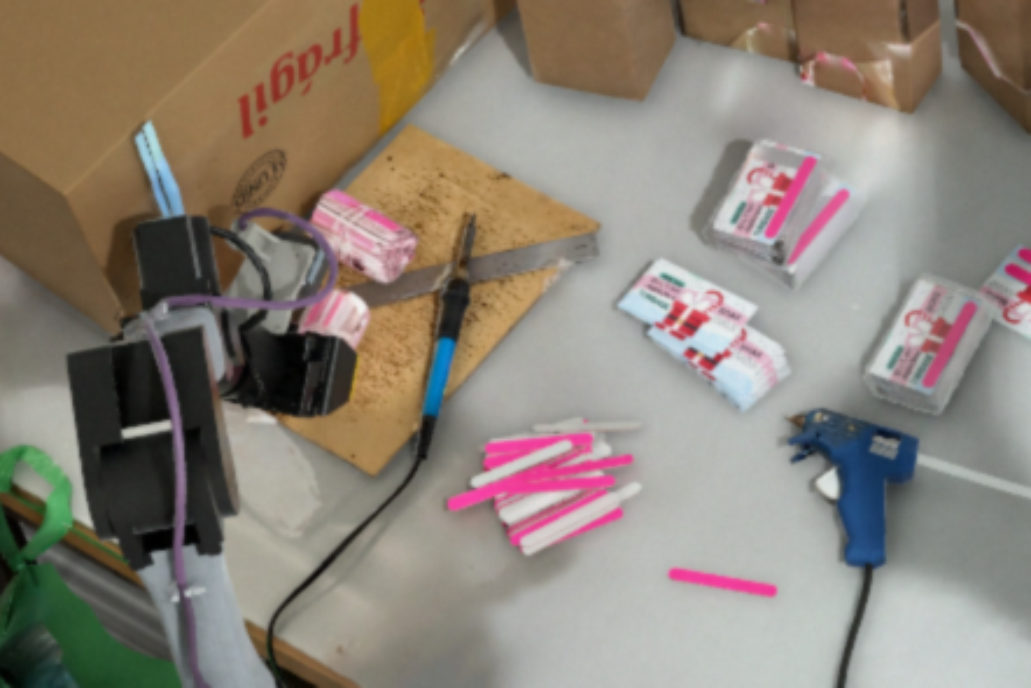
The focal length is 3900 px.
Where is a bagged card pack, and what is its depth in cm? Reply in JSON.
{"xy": [913, 374], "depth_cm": 284.9}
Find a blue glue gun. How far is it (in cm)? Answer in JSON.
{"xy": [850, 451], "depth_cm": 283.5}
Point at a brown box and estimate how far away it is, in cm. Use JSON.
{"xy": [588, 10], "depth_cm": 301.3}
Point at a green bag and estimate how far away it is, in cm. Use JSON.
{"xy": [24, 647], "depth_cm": 311.9}
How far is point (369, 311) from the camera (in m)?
3.012
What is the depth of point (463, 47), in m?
3.128
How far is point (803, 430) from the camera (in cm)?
285.8
